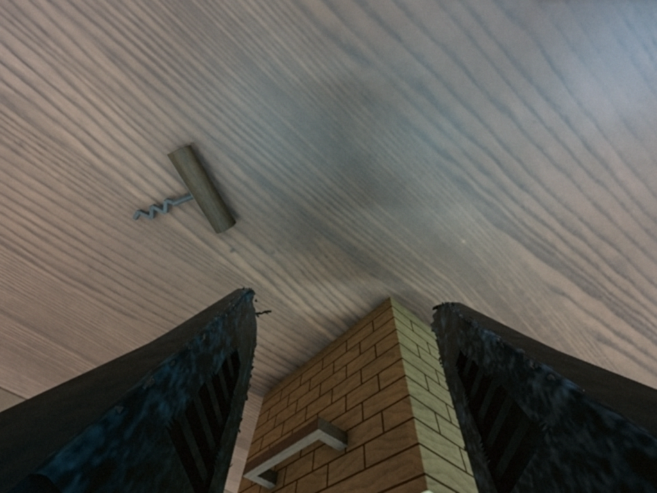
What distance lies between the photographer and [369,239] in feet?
0.73

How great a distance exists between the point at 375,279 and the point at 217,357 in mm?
188

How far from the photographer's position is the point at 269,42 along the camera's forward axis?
0.17 metres

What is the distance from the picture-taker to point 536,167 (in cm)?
19.0

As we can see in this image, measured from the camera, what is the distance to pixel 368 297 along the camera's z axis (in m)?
0.25

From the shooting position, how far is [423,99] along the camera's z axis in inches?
6.91

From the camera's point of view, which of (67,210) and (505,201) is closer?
(505,201)

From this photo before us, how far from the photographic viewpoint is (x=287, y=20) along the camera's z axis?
0.529 feet

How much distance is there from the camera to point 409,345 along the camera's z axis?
208mm

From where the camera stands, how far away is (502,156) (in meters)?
0.19

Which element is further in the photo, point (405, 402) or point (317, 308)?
point (317, 308)

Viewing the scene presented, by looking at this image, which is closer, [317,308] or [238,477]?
[317,308]

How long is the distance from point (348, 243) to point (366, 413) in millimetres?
116

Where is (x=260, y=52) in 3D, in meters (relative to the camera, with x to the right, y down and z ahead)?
(-0.039, -0.113, 0.169)

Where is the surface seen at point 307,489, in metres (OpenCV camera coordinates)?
(-0.014, 0.153, 0.183)

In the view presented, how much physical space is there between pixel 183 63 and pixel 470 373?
21.3 cm

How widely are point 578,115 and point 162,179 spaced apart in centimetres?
27.4
